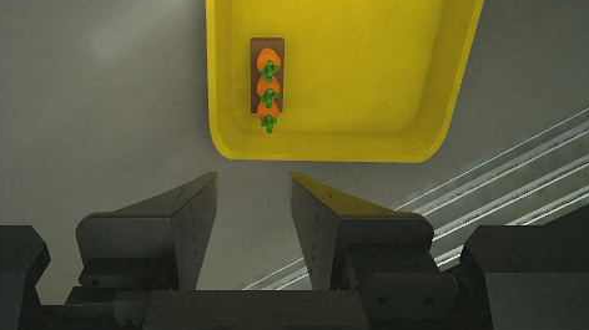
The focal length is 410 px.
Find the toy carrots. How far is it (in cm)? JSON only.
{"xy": [270, 57], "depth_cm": 23.5}
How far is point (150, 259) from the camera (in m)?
0.12
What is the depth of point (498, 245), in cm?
10.5
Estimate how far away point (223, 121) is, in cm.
27.6
